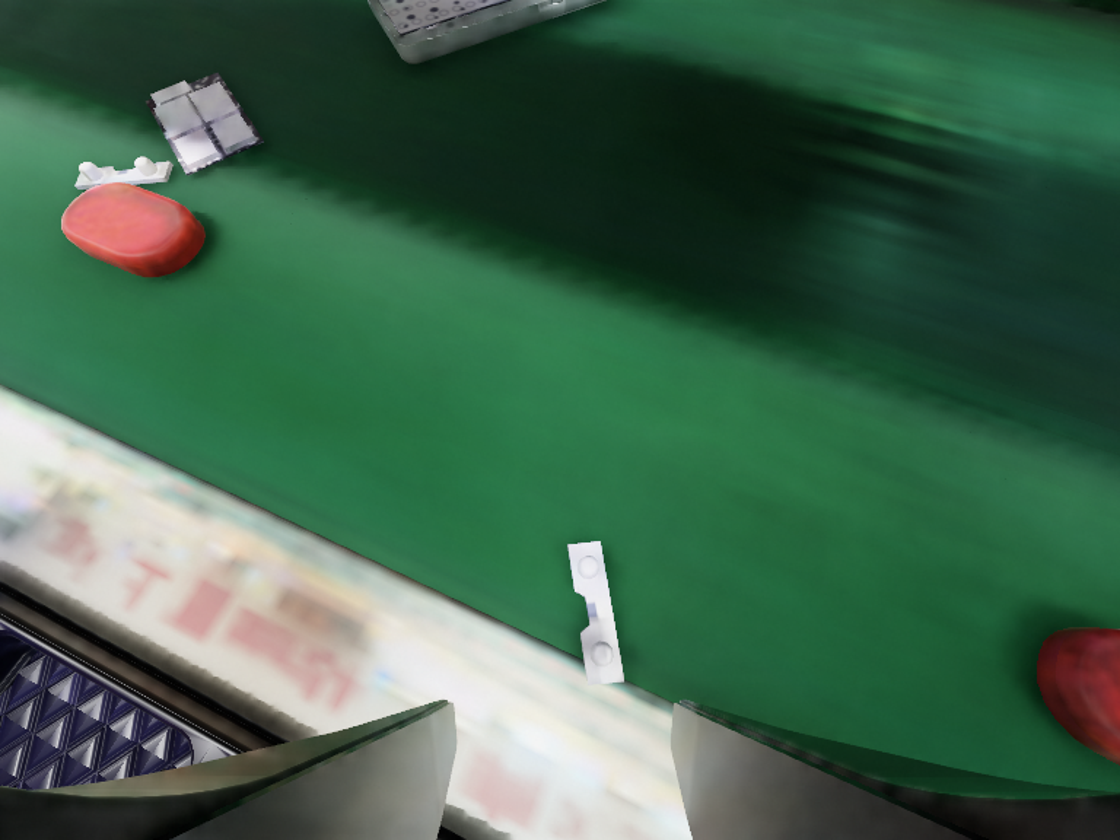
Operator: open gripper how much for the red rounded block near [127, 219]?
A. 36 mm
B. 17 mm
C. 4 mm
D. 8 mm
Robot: A
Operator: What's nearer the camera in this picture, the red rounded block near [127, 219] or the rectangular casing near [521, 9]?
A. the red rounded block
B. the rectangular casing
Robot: A
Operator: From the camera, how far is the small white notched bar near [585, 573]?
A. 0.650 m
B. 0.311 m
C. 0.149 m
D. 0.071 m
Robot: C
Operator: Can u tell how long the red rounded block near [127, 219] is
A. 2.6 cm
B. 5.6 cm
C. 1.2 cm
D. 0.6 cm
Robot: B
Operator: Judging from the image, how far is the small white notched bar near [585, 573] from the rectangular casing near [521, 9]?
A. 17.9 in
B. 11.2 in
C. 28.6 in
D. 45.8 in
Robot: B
